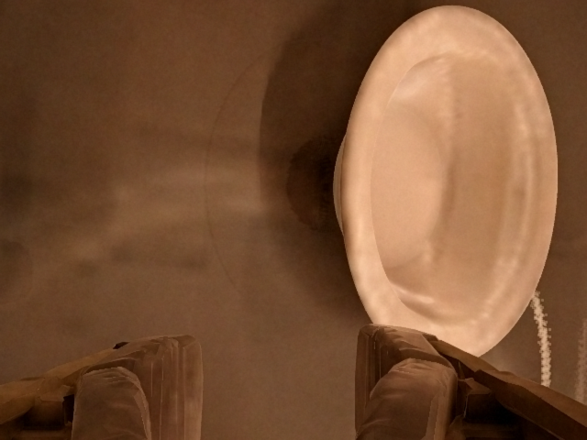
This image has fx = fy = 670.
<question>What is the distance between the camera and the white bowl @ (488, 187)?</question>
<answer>33.6 cm from the camera.</answer>
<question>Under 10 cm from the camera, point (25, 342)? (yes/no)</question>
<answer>no</answer>
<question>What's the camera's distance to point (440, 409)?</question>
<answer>It's roughly 7.8 cm from the lens.</answer>
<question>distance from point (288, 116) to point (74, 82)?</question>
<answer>They're about 9.0 cm apart.</answer>
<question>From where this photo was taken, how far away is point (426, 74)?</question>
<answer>30.1 cm.</answer>
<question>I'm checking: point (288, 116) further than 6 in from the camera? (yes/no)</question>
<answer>yes</answer>
